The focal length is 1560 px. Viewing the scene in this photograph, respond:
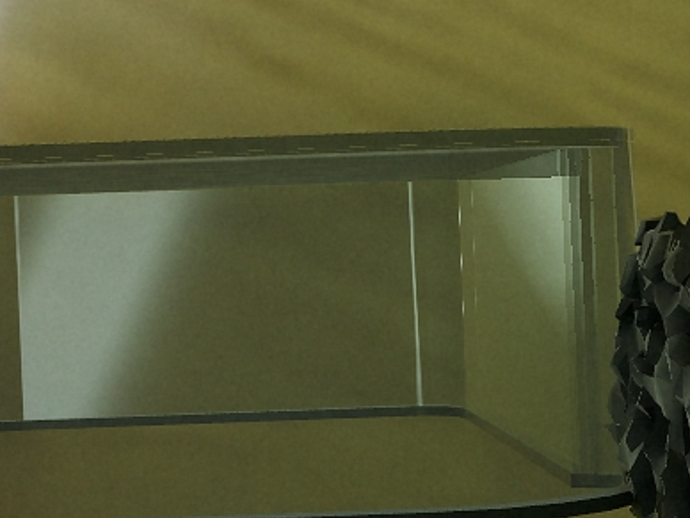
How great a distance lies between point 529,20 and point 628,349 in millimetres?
84

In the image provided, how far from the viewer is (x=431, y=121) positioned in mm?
175

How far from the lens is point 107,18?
0.169m

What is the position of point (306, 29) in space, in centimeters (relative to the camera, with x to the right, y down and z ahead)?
(-0.4, -2.5, 17.2)

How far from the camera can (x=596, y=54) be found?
6.94 inches

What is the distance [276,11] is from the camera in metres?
0.171

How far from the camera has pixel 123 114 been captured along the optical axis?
0.560ft

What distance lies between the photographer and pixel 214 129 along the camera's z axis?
0.565 ft

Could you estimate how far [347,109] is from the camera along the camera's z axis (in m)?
0.174

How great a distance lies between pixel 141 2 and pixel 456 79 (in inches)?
1.42

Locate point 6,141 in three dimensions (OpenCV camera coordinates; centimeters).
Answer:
(-3.7, -1.3, 17.0)

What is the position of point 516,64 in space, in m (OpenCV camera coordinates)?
(0.019, -0.022, 0.175)

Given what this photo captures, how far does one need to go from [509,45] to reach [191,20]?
36 millimetres

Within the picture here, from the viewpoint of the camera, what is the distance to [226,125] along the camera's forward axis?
0.172 m

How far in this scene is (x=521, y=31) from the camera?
175 mm
